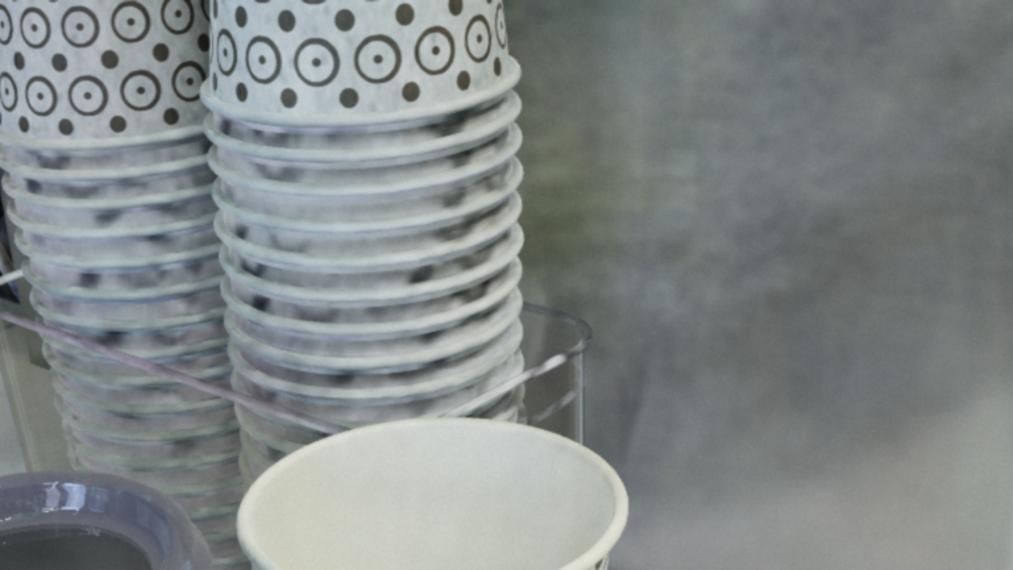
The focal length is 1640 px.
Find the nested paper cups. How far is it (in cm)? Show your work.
Location: (100, 269)
Opposite edges: (119, 243), (119, 305)
Apparent span = 305 - 243 = 62 px
Real span ≈ 2.0 cm
Depth = focal length * real span / apparent span = 1640 * 2.0 / 62 = 52.9 cm
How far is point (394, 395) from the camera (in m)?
0.456
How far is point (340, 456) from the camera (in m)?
0.408
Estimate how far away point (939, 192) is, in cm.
42.5
